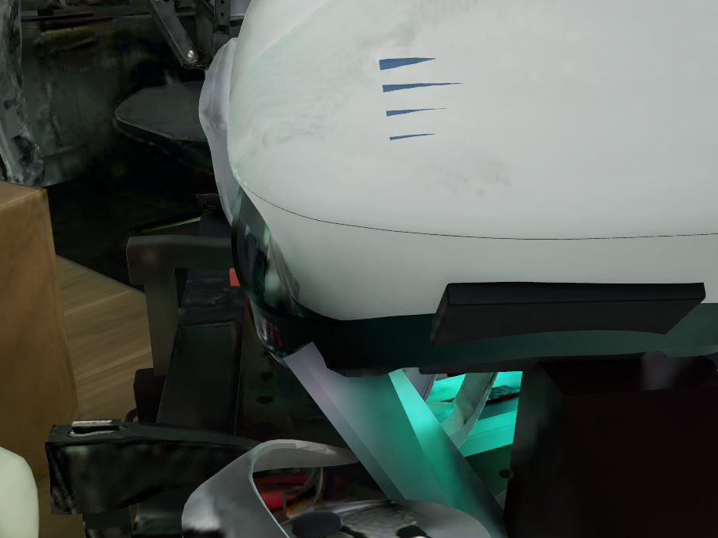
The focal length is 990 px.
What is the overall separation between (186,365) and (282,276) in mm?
274

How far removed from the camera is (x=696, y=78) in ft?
0.69

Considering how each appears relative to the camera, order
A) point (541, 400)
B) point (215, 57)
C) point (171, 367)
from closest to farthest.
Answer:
point (215, 57)
point (541, 400)
point (171, 367)

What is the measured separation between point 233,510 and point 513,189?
110mm

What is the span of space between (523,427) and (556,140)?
0.383ft

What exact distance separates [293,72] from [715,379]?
0.14 meters

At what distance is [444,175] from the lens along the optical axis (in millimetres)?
209

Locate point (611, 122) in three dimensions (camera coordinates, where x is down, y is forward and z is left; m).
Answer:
(-0.031, 0.208, -0.053)

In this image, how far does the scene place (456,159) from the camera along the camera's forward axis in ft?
0.69

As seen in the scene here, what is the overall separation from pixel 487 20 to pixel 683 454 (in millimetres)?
133

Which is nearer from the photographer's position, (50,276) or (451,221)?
(451,221)

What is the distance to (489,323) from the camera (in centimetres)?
24.6

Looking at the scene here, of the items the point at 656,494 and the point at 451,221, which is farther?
the point at 656,494

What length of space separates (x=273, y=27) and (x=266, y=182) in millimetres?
37

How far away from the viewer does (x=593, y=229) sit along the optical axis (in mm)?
208

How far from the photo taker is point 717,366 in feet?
1.48

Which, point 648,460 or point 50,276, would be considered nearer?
point 648,460

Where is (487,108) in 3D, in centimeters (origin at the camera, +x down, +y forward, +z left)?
(-3.4, 21.1, -2.8)

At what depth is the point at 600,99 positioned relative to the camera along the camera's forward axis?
209 millimetres

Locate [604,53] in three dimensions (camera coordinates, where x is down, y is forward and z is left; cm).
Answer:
(-4.6, 21.2, -5.3)

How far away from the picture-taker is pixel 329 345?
27.5 cm

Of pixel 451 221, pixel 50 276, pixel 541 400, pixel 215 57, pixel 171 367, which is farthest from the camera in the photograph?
pixel 50 276

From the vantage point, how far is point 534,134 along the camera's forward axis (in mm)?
209
